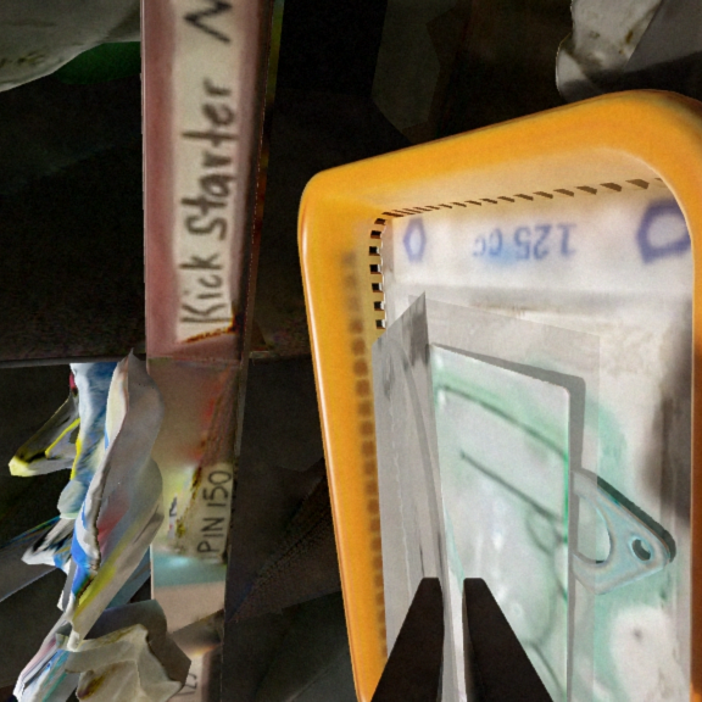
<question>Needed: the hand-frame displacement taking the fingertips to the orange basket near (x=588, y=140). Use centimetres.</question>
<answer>right 2.9 centimeters, up 8.0 centimeters, forward 4.8 centimeters</answer>
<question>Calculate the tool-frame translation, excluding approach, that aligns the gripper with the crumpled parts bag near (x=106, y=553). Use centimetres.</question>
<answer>left 12.9 centimeters, down 8.5 centimeters</answer>
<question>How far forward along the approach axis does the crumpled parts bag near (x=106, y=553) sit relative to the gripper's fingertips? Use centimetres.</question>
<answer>8.5 centimeters</answer>
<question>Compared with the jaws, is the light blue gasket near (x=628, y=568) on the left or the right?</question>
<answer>right</answer>
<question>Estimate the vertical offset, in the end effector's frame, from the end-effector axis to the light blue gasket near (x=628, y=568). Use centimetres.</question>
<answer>down 3.6 centimeters</answer>
